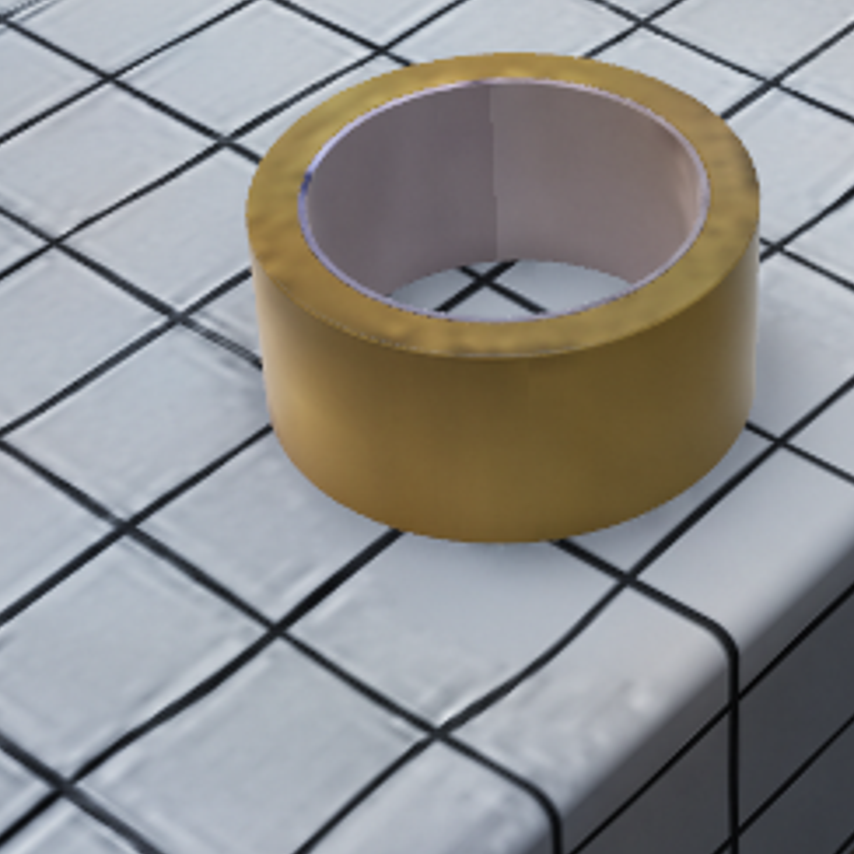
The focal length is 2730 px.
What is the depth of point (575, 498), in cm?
49.7
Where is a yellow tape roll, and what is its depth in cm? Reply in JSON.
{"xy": [519, 183], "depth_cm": 55.7}
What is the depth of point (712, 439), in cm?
51.3
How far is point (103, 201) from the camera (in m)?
0.58
